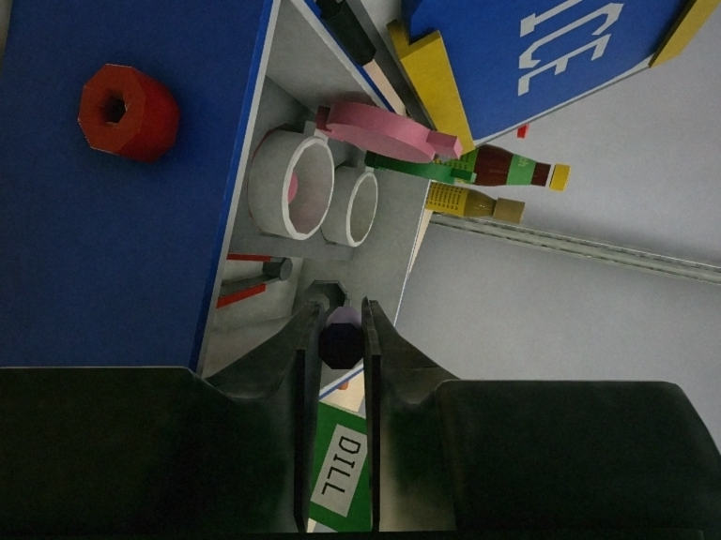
How far does the camera sit from the small bottle at (446, 204)? I need it in millimeters.
Answer: That's 596 millimetres.
In this picture, how far from the camera is the pot at (280, 165)? I need it in millimeters.
Answer: 179 millimetres.
depth check: the spot at (559, 518) vs the spot at (92, 286), which is farther
Answer: The spot at (92, 286), it's more distant.
I'm trying to tell which is farther from the camera, the spot at (85, 75) or the spot at (336, 490).
Answer: That's the spot at (336, 490).
Is distance camera to the spot at (275, 465) smaller than 200 millimetres? Yes or no?
Answer: yes
Estimate depth: the spot at (466, 349). I need it in millimeters.
Answer: Maybe 739 millimetres.
What's the camera's distance to the spot at (582, 168)? I need it in millimeters.
Answer: I'd estimate 646 millimetres.
How far is it from the pot at (280, 165) over to the small bottle at (446, 204)? I need it in millimeters.
Answer: I'd say 445 millimetres.
